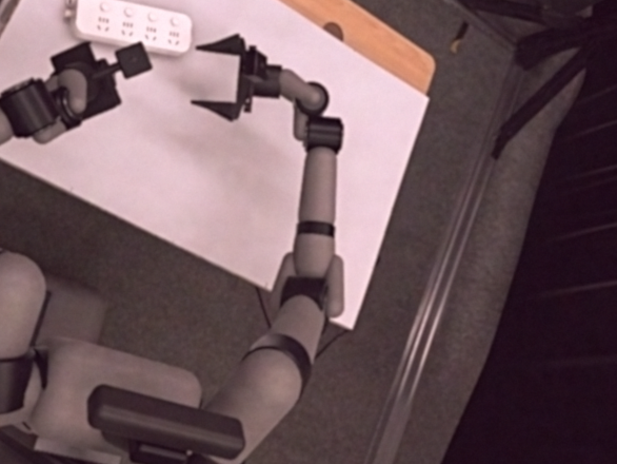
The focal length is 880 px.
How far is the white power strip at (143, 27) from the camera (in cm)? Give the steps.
Real size: about 22.1 cm
Edge pixels: (64, 11), (191, 37)
Size in pixels = sqrt((191 - 64)^2 + (37 - 11)^2) = 130 px
Depth = focal length * real size / size in pixels = 880 * 22.1 / 130 = 149.6 cm
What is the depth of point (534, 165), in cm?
284.9
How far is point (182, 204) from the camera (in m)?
1.516
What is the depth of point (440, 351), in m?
2.576
